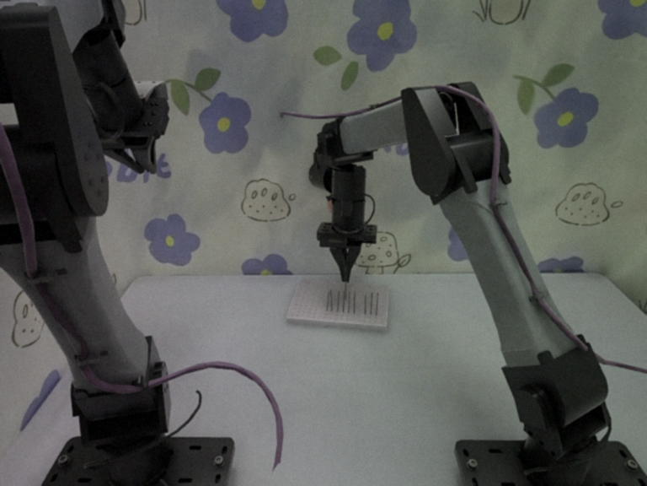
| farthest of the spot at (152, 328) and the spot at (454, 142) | the spot at (152, 328) |
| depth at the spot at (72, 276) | 316 mm |
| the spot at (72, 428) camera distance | 586 mm |
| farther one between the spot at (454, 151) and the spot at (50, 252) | the spot at (454, 151) |
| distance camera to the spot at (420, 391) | 638 mm |
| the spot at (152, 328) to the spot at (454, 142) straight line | 591 mm |
